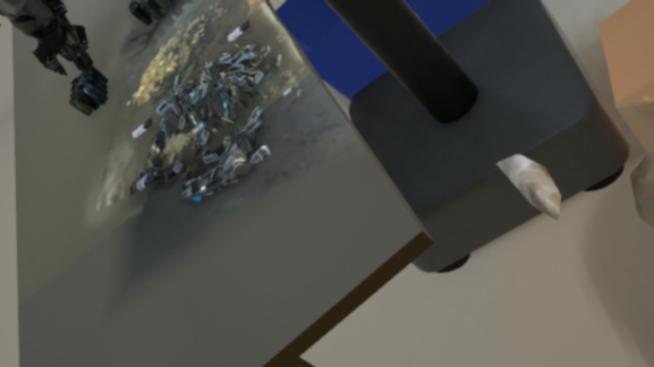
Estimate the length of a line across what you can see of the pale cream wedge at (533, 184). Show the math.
True size: about 5.8 cm
Opposite edges: (523, 194), (548, 172)
Size in the image = sqrt((548 - 523)^2 + (194 - 172)^2) = 33 px
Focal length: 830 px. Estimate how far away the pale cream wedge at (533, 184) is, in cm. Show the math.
Distance = focal length * true size / size in the image = 830 * 5.8 / 33 = 145.9 cm
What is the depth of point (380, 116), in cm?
223.2
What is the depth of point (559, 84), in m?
1.869
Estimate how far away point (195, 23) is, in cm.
179.0
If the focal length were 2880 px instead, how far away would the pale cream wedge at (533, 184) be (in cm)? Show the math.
Distance = focal length * true size / size in the image = 2880 * 5.8 / 33 = 506.2 cm
